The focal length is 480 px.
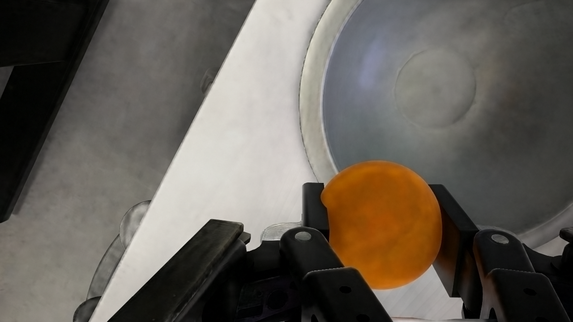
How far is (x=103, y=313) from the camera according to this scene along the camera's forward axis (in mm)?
261

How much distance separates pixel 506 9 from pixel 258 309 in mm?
219

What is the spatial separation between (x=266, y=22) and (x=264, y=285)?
140 mm

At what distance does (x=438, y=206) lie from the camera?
0.494 feet

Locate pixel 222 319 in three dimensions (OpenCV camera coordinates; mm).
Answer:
(-16, 40, 122)

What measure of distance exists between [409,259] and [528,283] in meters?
0.042

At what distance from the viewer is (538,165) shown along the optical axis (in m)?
0.266

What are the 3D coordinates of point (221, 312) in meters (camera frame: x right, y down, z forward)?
(-0.016, 0.038, 0.121)

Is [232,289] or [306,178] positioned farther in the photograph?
[306,178]

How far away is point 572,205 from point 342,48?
0.138 meters

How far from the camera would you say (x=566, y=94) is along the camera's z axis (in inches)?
10.16

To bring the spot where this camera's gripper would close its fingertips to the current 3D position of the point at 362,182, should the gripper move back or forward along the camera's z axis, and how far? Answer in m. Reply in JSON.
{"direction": "back", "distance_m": 0.028}

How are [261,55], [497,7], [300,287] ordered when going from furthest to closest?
[497,7] > [261,55] > [300,287]

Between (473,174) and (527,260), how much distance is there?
0.574ft

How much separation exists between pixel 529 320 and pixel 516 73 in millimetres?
220

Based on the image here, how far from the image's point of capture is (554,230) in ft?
0.793

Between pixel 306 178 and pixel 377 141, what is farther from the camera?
pixel 377 141

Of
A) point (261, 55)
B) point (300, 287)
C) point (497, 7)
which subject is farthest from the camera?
point (497, 7)

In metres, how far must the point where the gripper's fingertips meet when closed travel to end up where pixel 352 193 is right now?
0.032

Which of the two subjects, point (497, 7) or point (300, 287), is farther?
point (497, 7)

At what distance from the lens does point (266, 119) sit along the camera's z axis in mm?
233

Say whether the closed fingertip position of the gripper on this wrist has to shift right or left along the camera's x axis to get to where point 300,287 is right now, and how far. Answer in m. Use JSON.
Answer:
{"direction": "left", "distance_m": 0.027}

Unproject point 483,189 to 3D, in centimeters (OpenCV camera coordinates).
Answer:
(11.2, 1.6, 27.6)

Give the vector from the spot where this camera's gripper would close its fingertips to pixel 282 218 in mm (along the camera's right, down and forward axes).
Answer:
(-32, 13, 73)

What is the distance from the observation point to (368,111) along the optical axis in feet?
0.930

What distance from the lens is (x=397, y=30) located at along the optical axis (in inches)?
10.69

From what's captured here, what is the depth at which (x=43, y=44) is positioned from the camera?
0.554m
